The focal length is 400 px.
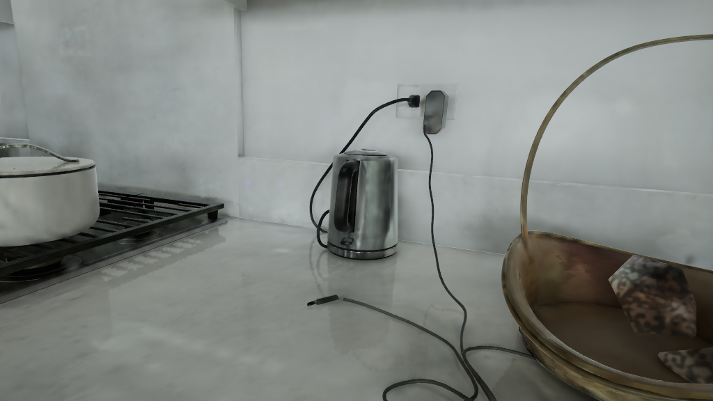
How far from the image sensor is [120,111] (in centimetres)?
108.2

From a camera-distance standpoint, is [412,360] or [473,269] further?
[473,269]

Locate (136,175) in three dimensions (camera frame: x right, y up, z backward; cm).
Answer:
(-59.9, 6.9, -110.3)

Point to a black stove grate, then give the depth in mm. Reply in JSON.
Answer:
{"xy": [214, 210], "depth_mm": 915}

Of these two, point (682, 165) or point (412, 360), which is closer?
point (412, 360)

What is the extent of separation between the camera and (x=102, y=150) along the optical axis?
3.714 feet

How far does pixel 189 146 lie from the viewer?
1021mm

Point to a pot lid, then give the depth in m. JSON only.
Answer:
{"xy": [31, 166], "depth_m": 0.628}

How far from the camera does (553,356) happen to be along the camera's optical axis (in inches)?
13.76

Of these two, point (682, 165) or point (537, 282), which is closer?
point (537, 282)

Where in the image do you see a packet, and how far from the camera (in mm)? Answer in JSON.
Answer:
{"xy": [663, 285], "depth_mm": 471}

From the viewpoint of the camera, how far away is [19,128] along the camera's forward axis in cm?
128.0

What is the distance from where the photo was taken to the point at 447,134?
32.13 inches

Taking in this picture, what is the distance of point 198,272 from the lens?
660 mm

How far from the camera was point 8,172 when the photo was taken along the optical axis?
1.898 feet

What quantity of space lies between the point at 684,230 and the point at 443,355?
1.715 ft

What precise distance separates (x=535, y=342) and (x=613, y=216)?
1.526ft

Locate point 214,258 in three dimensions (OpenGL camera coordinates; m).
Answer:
(-0.254, -0.104, -0.724)

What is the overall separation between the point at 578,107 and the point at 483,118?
0.538 ft

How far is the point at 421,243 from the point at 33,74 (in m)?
1.210

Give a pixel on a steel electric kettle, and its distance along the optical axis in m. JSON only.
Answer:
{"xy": [376, 172], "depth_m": 0.713}
